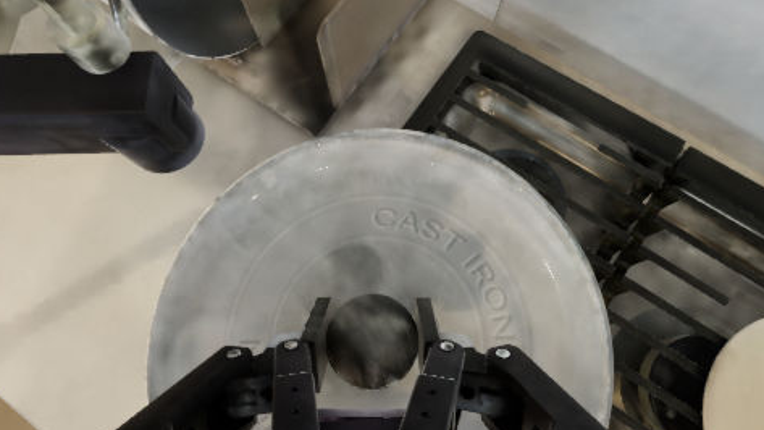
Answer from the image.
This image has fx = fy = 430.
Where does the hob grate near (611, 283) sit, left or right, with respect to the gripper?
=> Right
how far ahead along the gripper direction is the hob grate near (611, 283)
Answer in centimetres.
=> Around 19 cm
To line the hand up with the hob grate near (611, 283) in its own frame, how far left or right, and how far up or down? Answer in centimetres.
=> 21 cm right / 7 cm down
